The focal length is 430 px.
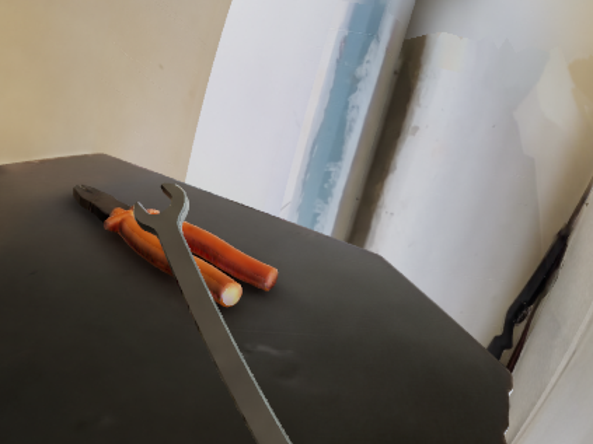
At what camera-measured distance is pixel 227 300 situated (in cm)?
26.6

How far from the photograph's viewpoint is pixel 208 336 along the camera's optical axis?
4.80 inches

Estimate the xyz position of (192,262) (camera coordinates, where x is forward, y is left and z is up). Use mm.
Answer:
(138, 34, -13)

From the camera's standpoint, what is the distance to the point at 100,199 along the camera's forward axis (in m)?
0.361

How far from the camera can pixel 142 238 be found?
0.295 m

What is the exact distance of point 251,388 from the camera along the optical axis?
0.367 feet

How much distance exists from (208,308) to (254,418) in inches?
1.44

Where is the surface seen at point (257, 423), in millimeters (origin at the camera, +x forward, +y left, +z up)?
(106, 11, -53)

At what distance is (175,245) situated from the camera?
0.468 ft

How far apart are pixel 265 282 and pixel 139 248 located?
94 millimetres

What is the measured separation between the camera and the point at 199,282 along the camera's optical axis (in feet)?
0.438

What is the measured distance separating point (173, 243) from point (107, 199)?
25.8 centimetres

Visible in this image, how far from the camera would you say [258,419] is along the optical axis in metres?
0.106

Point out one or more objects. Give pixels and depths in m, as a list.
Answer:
- small silver spanner (185, 266): 0.137 m
